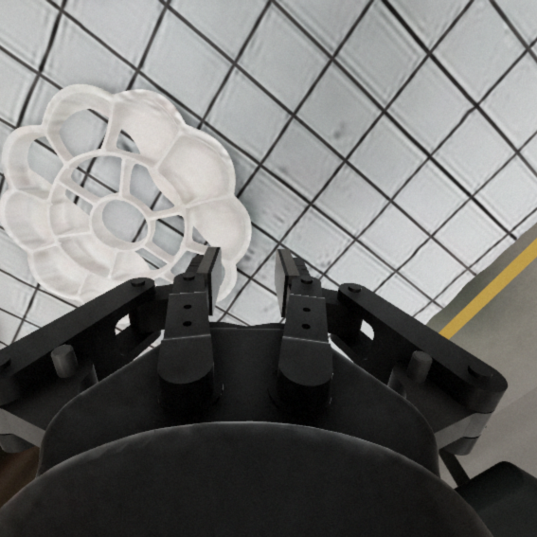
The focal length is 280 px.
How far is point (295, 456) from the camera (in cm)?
2.7
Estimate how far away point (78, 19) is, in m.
0.17
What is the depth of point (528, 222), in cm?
22.5
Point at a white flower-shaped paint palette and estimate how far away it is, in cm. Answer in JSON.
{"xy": [33, 214], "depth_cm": 21.7}
